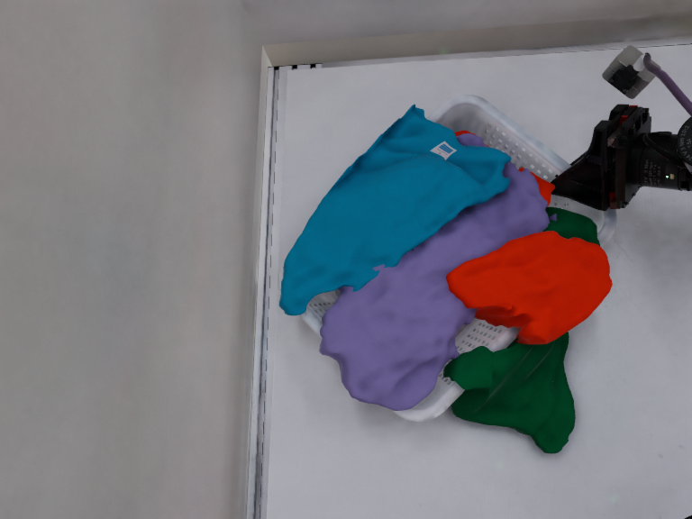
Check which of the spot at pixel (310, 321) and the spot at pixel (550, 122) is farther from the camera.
the spot at pixel (550, 122)

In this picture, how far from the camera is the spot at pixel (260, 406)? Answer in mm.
roughly 760 millimeters

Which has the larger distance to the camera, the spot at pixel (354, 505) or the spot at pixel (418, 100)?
the spot at pixel (418, 100)

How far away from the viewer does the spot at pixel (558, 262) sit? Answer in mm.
roughly 582 millimeters

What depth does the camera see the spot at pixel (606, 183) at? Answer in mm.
roughly 599 millimeters

